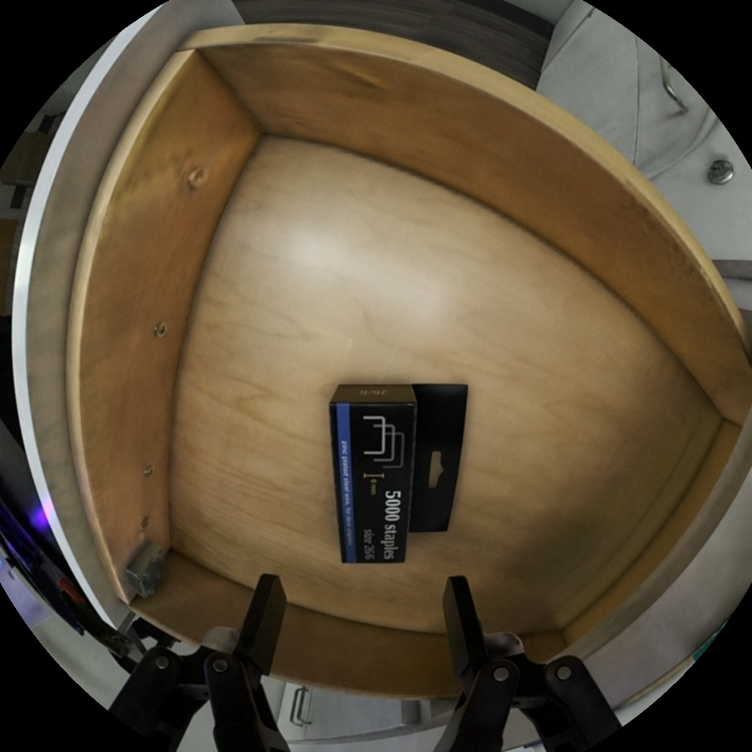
The point at x=436, y=275 within 31 centimetres of the fingers' ends? True or false?
=> True
The point at x=557, y=569 within 31 centimetres of the fingers' ends? True or false?
=> True
The point at x=603, y=585 within 18 centimetres of the fingers' ends? True or false?
=> False
